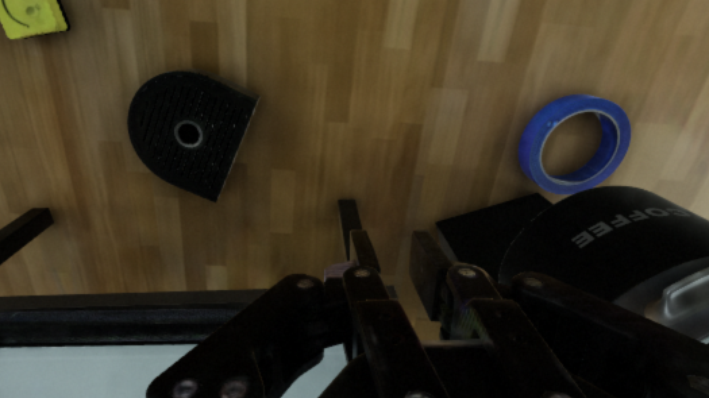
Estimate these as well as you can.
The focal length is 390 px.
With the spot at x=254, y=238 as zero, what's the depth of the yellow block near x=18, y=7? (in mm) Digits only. -139
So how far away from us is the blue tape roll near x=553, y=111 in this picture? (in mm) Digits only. 419
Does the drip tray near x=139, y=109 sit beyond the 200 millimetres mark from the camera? Yes
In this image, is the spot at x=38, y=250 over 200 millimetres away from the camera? Yes
